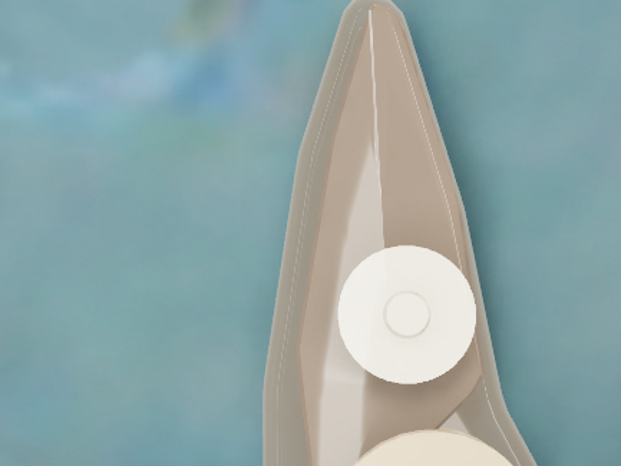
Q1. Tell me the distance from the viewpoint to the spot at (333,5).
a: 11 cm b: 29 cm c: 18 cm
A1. c

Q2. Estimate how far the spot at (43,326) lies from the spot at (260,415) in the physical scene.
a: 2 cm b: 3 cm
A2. b

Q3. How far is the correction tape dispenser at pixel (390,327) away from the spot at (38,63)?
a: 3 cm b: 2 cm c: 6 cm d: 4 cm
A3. c

